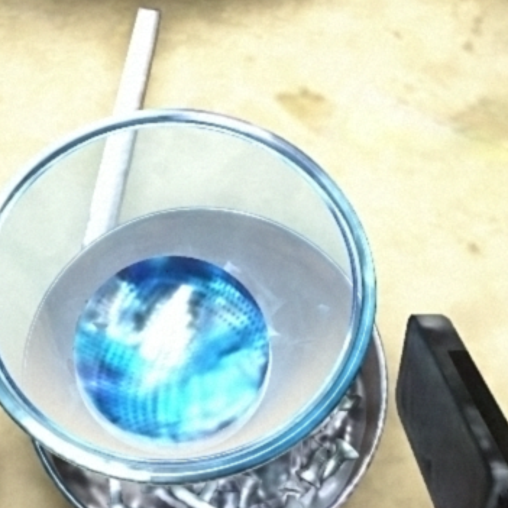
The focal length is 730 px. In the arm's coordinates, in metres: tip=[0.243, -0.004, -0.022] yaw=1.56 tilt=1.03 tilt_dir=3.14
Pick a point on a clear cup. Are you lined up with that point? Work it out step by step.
Clear cup: at (269, 335)
Going straight down, the gripper lands at: (169, 381)
Gap right in the image ≈ 0.025 m
Gap up in the image ≈ 0.008 m
Image right, in the arm's axes = (cos(yaw), sin(yaw)) = (cos(1.56), sin(1.56)) = (0.011, 1.000)
Image up, in the arm's axes = (-sin(yaw), cos(yaw)) = (-1.000, 0.011)
Move = gap right × image right + gap up × image up = 0.025 × (0.011, 1.000) + 0.008 × (-1.000, 0.011) = (-0.008, 0.025) m
Goal = tip + move = (0.243, -0.004) + (-0.008, 0.025) = (0.235, 0.021) m
Distance to move = √((-0.008)² + 0.025²) = 0.026 m
Lined up (within 0.02 m)? 0.026 ≥ 0.02, so no
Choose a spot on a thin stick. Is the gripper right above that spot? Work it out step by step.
Thin stick: at (139, 62)
Going straight down, the gripper lands at: (169, 381)
Gap right in the image ≈ -0.011 m
Gap up in the image ≈ 0.121 m
Image right, in the arm's axes = (cos(yaw), sin(yaw)) = (cos(1.56), sin(1.56)) = (0.011, 1.000)
Image up, in the arm's axes = (-sin(yaw), cos(yaw)) = (-1.000, 0.011)
Move = gap right × image right + gap up × image up = -0.011 × (0.011, 1.000) + 0.121 × (-1.000, 0.011) = (-0.121, -0.010) m
Goal = tip + move = (0.243, -0.004) + (-0.121, -0.010) = (0.122, -0.014) m
Distance to move = √((-0.121)² + (-0.010)²) = 0.121 m
Lined up (within 0.02 m)? 0.121 ≥ 0.02, so no
